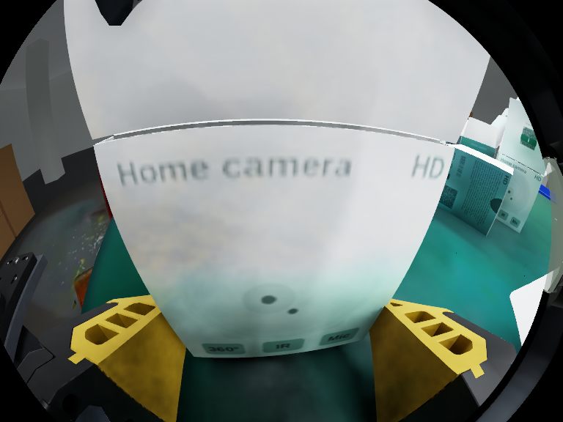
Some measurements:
What's the camera depth reading for the spot at [113, 67]? -> 21 mm.
Determine the distance from the spot at [113, 223] to the spot at [278, 313]. -> 235 mm.
So how far away from us is the spot at [354, 328] in this picture? -> 81 mm.
What's the distance to the spot at [371, 408] from the camera position? -> 66 mm.
